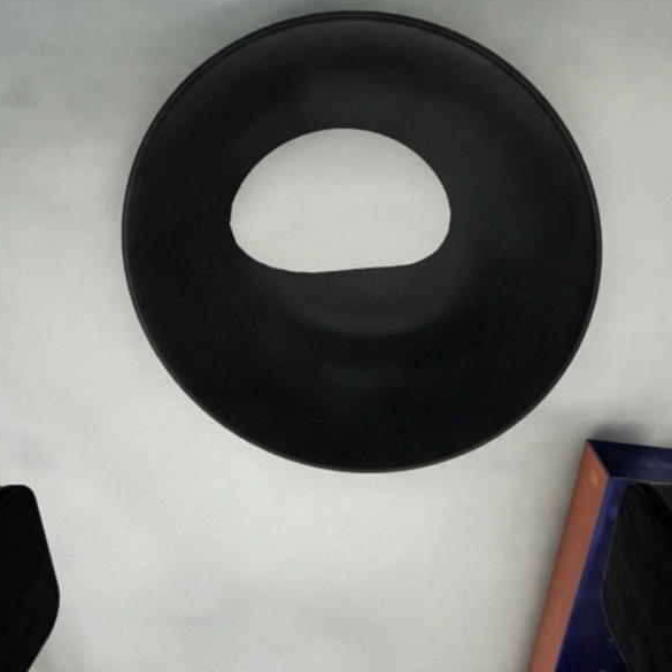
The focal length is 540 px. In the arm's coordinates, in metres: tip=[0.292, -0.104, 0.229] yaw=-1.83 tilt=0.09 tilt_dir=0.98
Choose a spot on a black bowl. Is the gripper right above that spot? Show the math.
Black bowl: pixel (358, 362)
Where the gripper would land: (383, 244)
Offset right in the picture ≈ -0.011 m
Offset up in the picture ≈ -0.057 m
Picture right, in the arm's axes = (cos(yaw), sin(yaw)) = (cos(-1.83), sin(-1.83)) = (-0.256, -0.967)
Picture up, in the arm's axes = (-sin(yaw), cos(yaw)) = (0.967, -0.256)
Move = offset right * picture right + offset up * picture up = -0.011 * (-0.256, -0.967) + (-0.057) * (0.967, -0.256) = (-0.052, 0.025) m
Target = tip + move = (0.292, -0.104) + (-0.052, 0.025) = (0.240, -0.079) m
Distance to move = sqrt((-0.052)^2 + 0.025^2) = 0.058 m
Lined up (within 0.02 m)? 0.058 >= 0.02, so no
